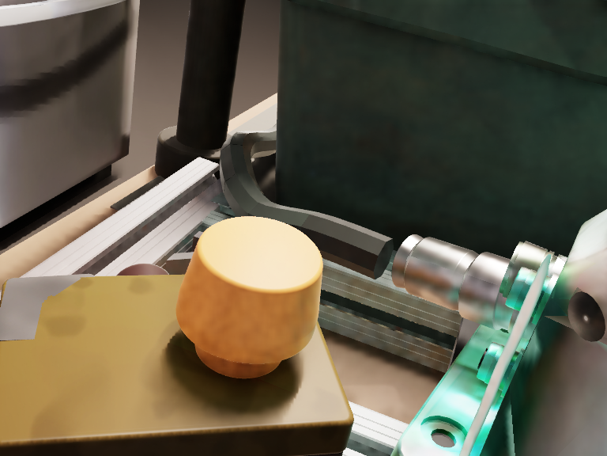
(1) what depth is point (282, 226) at
Solution: About 8.8 in from the camera.
(2) Tell me the distance from the viewpoint to point (426, 312).
Solution: Somewhere near 13.1 in.
(3) Estimate depth: point (516, 360).
Solution: Around 8.6 in.
(4) point (285, 17) vs point (213, 81), which is further away
Solution: I think point (213, 81).
(5) How far back is point (322, 344) relative to point (546, 289), as seen by the camera?
Solution: Depth difference is 1.3 in.
